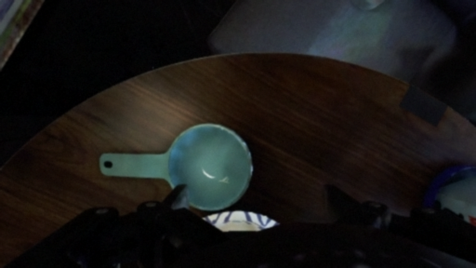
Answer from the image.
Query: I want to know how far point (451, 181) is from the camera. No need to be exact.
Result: 0.28 metres
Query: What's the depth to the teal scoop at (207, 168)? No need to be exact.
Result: 0.26 metres
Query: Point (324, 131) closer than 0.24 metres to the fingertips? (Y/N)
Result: Y
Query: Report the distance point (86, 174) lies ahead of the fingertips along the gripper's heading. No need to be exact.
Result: 0.09 metres
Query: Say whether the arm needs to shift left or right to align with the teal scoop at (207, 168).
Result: left
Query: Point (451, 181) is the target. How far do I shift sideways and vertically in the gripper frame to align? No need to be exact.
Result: right by 0.23 metres, down by 0.02 metres
